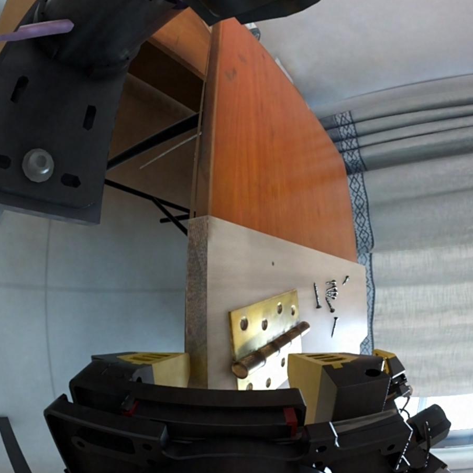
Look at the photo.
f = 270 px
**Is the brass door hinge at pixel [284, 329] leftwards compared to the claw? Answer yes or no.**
No.

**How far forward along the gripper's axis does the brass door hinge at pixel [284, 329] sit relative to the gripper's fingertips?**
About 6.7 cm, forward only.

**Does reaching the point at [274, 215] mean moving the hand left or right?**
Confirmed: right.

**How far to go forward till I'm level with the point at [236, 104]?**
About 12.7 cm, forward only.

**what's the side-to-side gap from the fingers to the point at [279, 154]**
Around 5.4 cm to the right.

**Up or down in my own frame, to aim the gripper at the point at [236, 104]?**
Move up.

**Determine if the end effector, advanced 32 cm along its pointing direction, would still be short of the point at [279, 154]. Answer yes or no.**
No.

